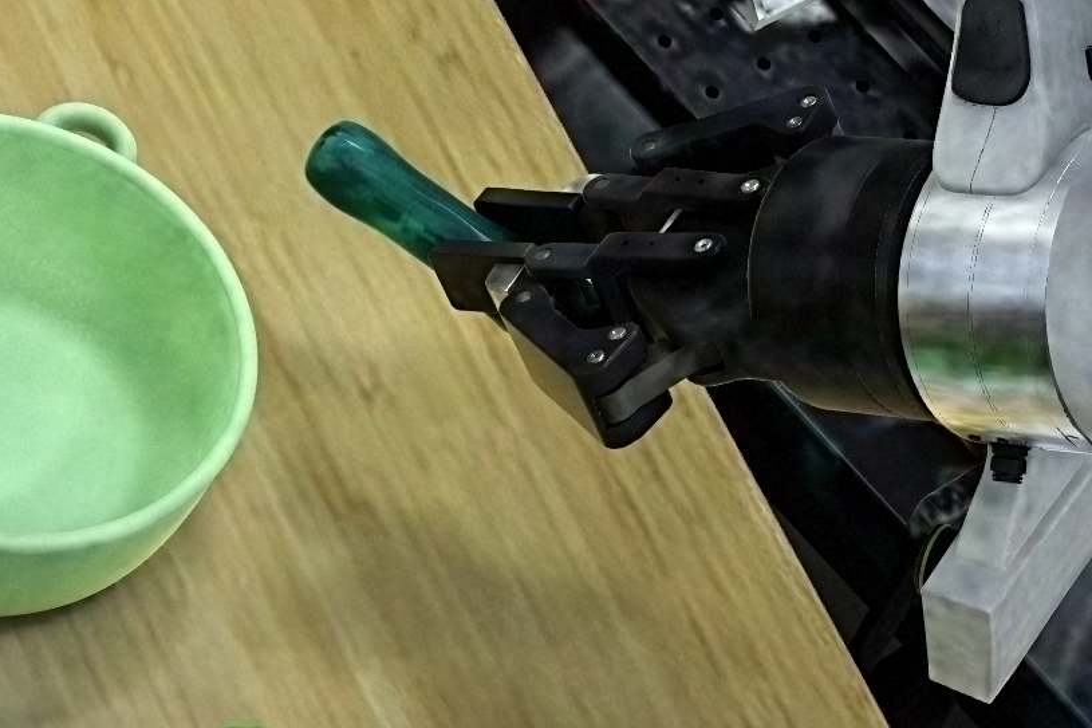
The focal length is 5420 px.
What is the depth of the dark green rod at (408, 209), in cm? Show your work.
True size ≈ 2.1 cm
Opposite edges: (388, 238), (430, 179)
Apparent size = √((430 − 388)² + (238 − 179)²) = 72 px
Depth = focal length × true size ÷ apparent size = 5420 × 2.1 ÷ 72 = 158.1 cm
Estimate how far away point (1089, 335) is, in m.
1.38
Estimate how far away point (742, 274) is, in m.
1.48
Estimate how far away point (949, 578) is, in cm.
145.4
